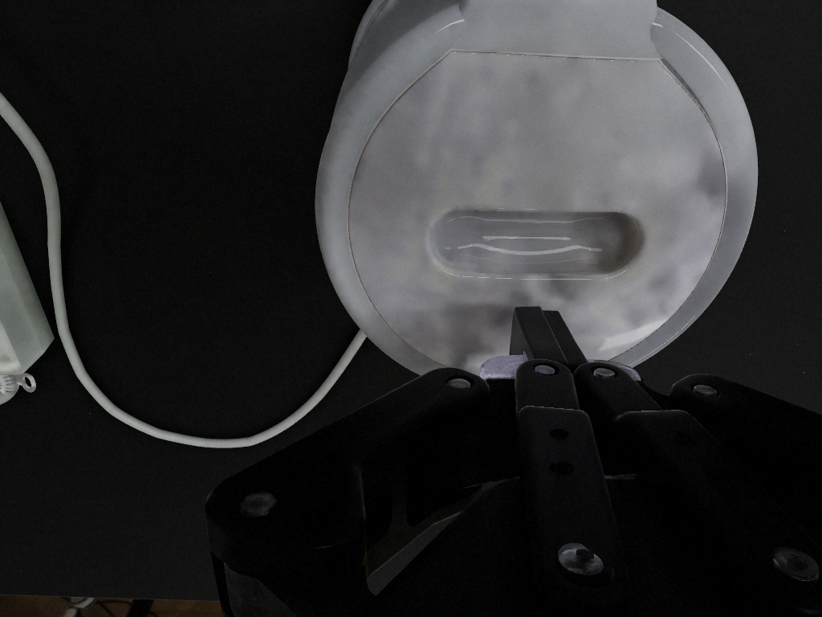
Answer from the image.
Going by the hand-eye camera, the hand must shift toward the white power cord at (x=16, y=122) up.
The side-to-side move that centers the gripper on the surface at (x=152, y=249) is 0.197 m left.
Seen from the wrist camera, the surface at (x=131, y=488) is offset from the fingertips by 0.261 m left.
The lateral offset of the white power cord at (x=16, y=122) from the gripper fingertips is 0.218 m left.
The gripper, to aim squarely at the surface at (x=131, y=488), must move in the image down.
